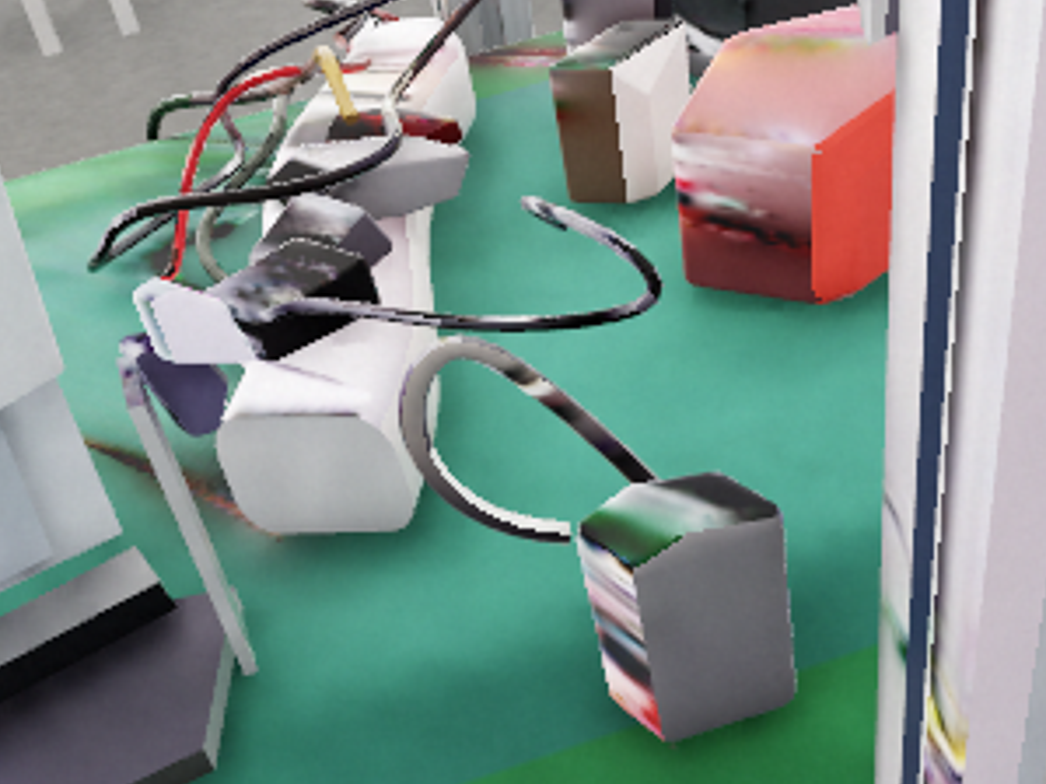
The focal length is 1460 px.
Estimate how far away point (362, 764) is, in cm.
40.9
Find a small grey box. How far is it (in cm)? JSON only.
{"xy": [725, 551], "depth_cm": 35.1}
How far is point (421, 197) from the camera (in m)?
0.53
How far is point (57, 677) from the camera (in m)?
0.43
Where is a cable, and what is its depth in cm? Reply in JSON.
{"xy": [327, 61], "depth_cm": 52.0}
